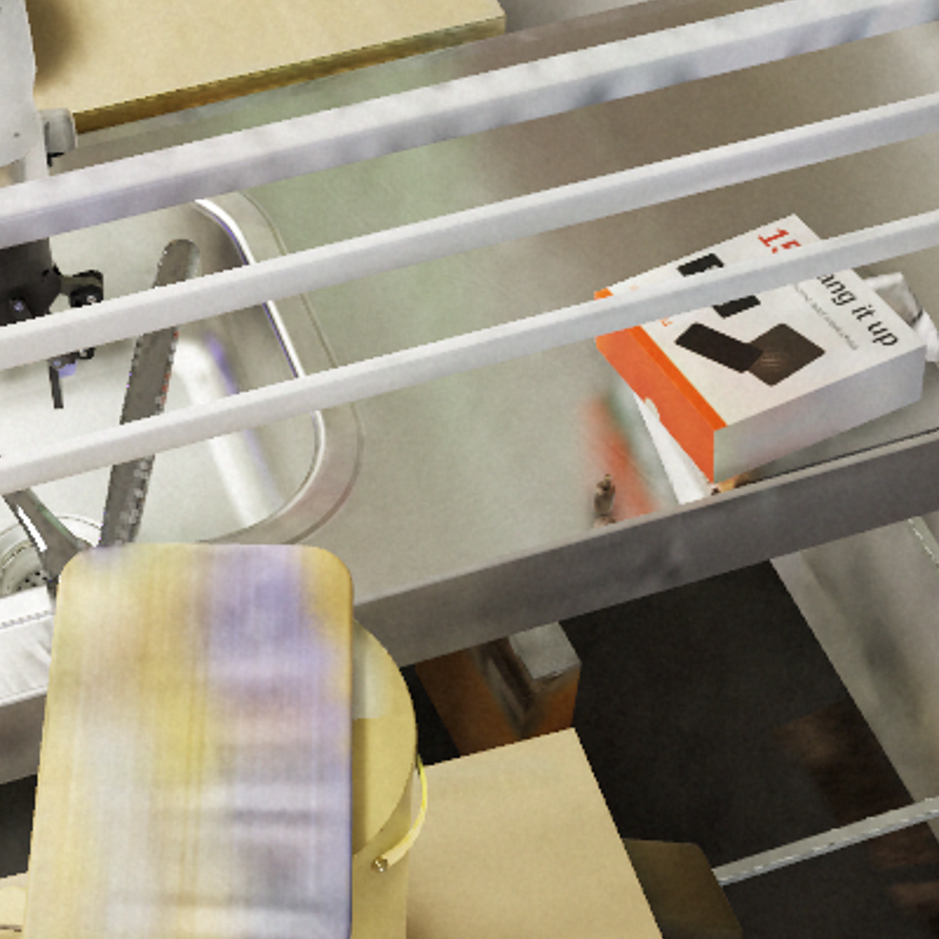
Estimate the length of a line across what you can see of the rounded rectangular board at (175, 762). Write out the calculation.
True size ≈ 14.9 cm
Edge pixels: (40, 762), (351, 764)
Size in pixels = sqrt((351 - 40)^2 + (764 - 762)^2) = 311 px
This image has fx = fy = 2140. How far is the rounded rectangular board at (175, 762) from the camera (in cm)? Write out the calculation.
Depth = focal length * true size / size in pixels = 2140 * 14.9 / 311 = 102.5 cm
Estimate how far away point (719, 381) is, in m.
1.42
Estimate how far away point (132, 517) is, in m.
1.40
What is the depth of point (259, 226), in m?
1.63
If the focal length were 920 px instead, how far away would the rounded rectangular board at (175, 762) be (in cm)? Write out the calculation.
Depth = focal length * true size / size in pixels = 920 * 14.9 / 311 = 44.1 cm
